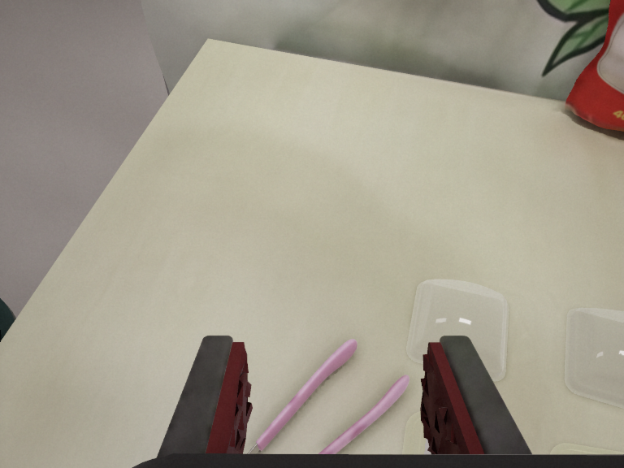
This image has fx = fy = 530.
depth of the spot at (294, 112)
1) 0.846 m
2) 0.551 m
2
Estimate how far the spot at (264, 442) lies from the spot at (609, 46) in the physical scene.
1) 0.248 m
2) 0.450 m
2
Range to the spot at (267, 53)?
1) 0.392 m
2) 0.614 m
2
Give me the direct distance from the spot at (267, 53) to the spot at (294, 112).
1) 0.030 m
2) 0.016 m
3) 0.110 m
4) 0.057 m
3
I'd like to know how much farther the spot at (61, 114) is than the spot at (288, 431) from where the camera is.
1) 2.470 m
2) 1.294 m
2
